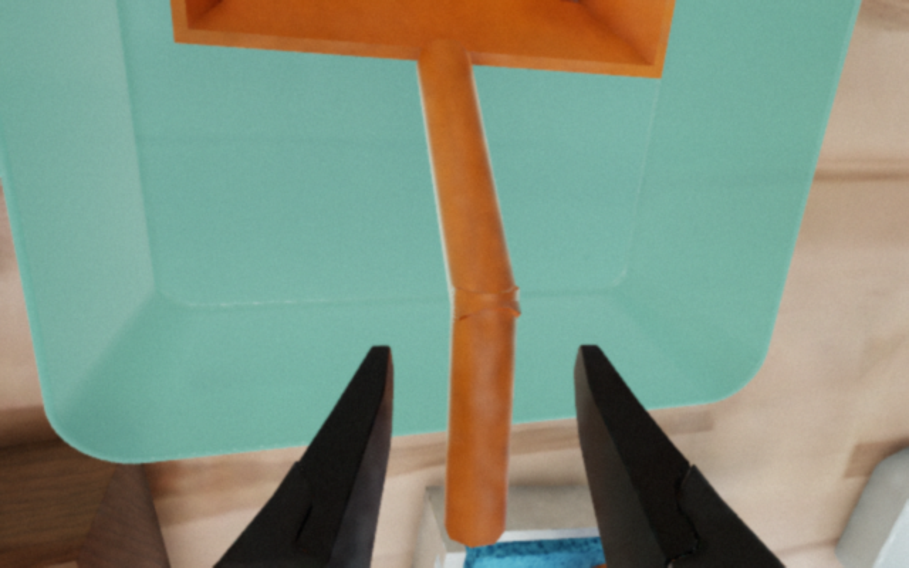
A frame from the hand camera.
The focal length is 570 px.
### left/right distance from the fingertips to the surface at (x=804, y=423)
16.8 cm right

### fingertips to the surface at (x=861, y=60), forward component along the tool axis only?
13.4 cm

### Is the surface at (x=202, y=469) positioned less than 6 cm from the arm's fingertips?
no

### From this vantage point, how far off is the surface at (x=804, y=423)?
28.6 cm

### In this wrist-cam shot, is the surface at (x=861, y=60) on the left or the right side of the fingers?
right

